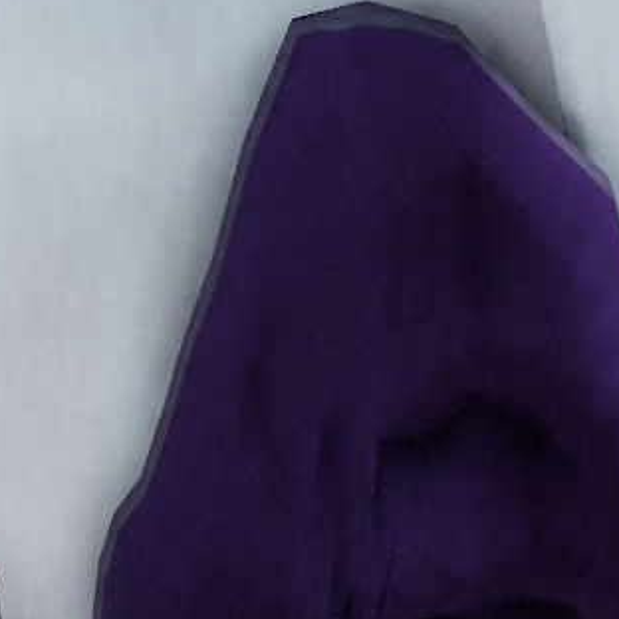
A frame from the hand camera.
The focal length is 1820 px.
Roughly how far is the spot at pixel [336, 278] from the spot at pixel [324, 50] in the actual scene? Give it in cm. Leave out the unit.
2.3
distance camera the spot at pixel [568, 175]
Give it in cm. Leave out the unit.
17.2
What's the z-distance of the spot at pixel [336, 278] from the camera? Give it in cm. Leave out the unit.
18.2
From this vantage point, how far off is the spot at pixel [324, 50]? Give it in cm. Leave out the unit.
18.3
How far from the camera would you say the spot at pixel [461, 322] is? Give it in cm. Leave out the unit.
17.9
